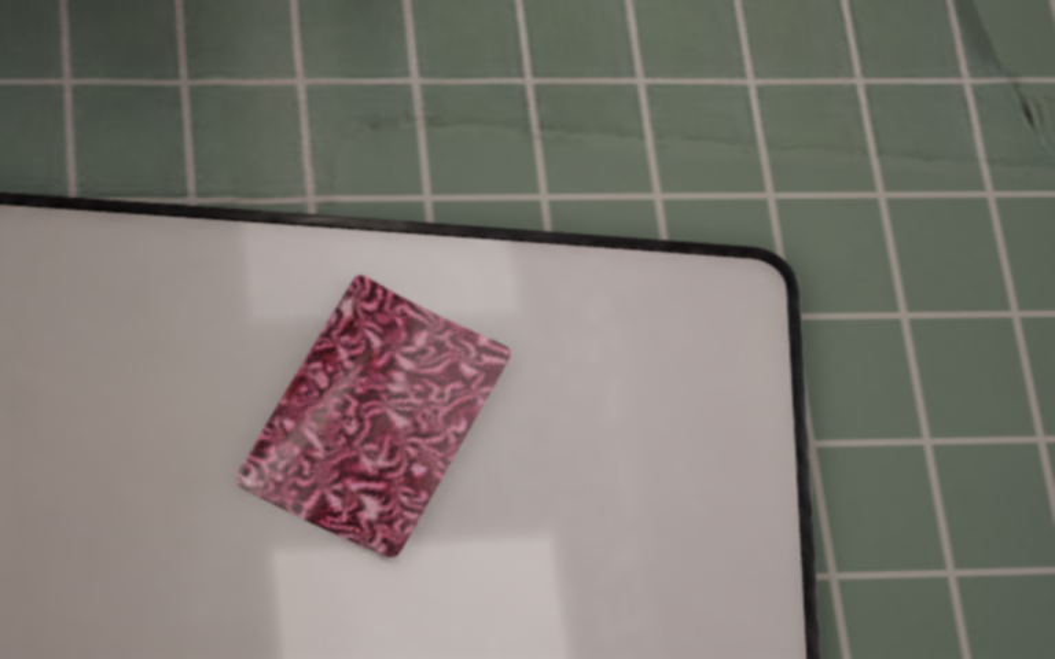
the pink patterned rectangle grip opening ... 0.056 meters
